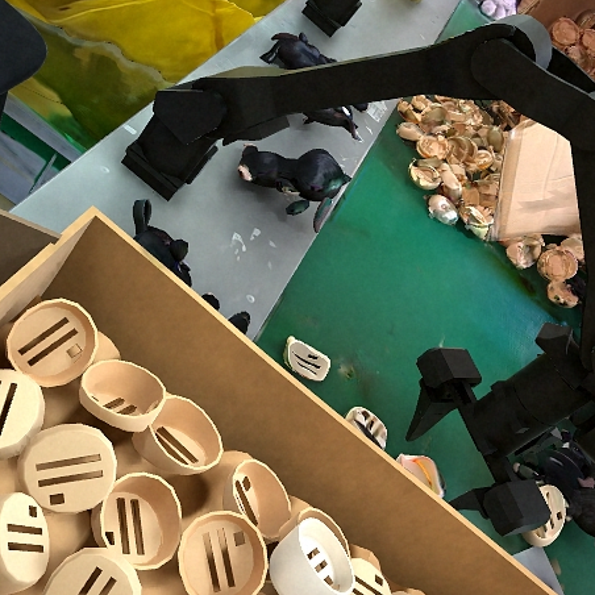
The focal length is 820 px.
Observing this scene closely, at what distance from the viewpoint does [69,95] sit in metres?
1.565

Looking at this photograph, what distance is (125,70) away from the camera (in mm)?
1380

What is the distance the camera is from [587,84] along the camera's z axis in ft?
2.097

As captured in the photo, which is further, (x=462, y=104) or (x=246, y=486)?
(x=462, y=104)

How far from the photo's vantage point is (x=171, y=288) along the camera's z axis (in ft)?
1.860

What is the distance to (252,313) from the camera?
0.803m

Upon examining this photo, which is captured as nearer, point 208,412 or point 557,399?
point 208,412

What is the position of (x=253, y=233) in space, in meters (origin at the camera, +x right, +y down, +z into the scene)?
(-0.048, -0.069, 0.880)

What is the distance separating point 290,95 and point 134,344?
0.871ft

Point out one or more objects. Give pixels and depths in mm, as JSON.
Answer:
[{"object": "slotted plastic container", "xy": [292, 590], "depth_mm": 514}, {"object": "black toy animal", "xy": [290, 53], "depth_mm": 1119}]

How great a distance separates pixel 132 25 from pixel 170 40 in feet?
0.229

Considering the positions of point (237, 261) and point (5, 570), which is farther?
point (237, 261)

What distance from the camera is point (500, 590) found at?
622 millimetres

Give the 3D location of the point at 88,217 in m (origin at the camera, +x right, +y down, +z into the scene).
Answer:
(-0.141, -0.054, 0.549)

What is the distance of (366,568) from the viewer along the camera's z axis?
0.584 meters

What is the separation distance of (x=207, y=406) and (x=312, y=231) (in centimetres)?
38.2

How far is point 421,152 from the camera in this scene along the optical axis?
1.278 metres

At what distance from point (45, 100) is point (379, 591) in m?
1.303
